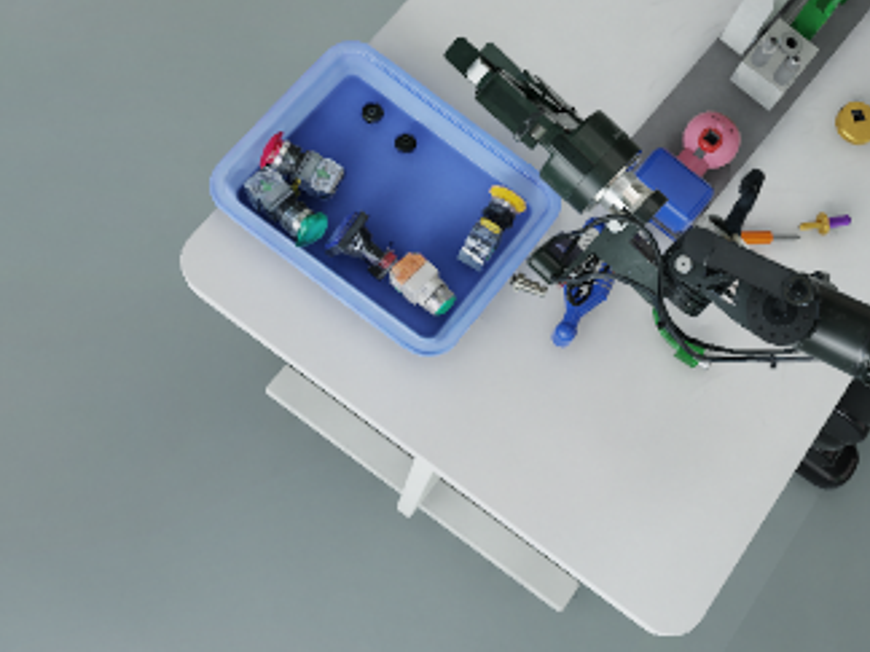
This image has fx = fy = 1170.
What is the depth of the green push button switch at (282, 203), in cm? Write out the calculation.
Real size ≈ 8.5 cm
Opposite edges: (253, 174), (318, 238)
Size in the image = √((318 − 253)² + (238 − 174)²) = 91 px
Depth = focal length × real size / size in the image = 1170 × 8.5 / 91 = 109.3 cm
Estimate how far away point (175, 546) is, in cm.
172.3
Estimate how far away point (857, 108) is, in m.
1.26
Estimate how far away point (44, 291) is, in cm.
179.1
